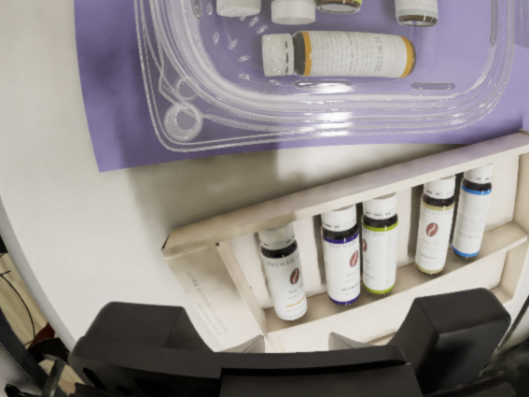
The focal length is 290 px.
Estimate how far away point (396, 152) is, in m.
0.175
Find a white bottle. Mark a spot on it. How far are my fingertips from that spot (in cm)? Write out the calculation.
Where the fingertips would meet: at (296, 339), depth ≈ 15.3 cm
White bottle: at (285, 281), depth ≈ 17.6 cm
Forward = object depth − fingertip depth = 17.6 − 15.3 = 2.3 cm
Right of the fingertips ≈ -0.7 cm
Down from the fingertips ≈ -2.9 cm
Distance = √(forward² + right² + down²) = √(2.3² + (-0.7)² + (-2.9)²) = 3.8 cm
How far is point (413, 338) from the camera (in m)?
0.051
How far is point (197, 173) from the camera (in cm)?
16.5
